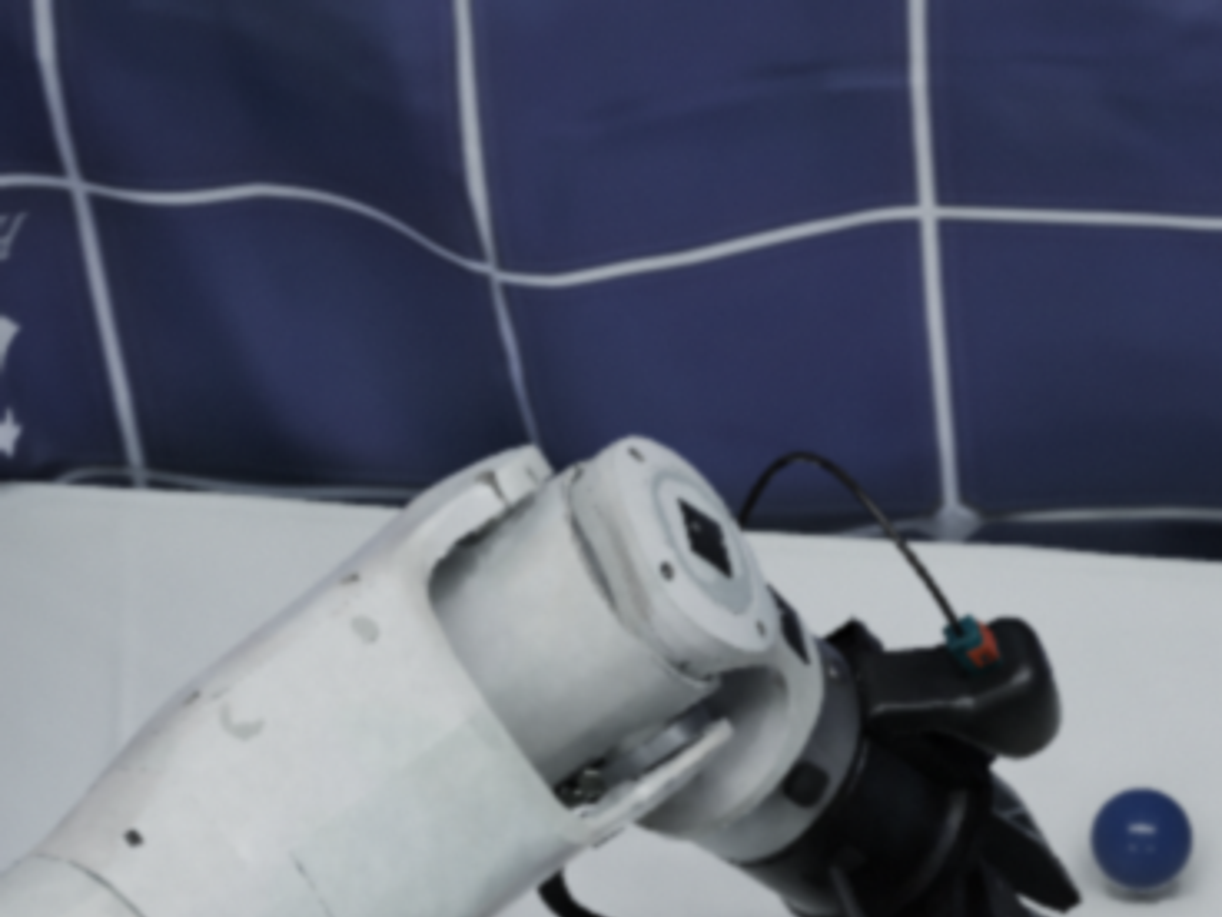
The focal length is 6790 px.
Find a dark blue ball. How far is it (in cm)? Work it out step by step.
Pixel: (1120, 838)
Edges: (1089, 838), (1192, 838)
Span in the image = 1192 - 1089 = 103 px
True span ≈ 3.4 cm
Depth = focal length · true span / span in the image = 6790 · 3.4 / 103 = 224.1 cm
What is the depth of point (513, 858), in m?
1.92
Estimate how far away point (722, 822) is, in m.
2.01
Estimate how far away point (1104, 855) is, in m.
2.27
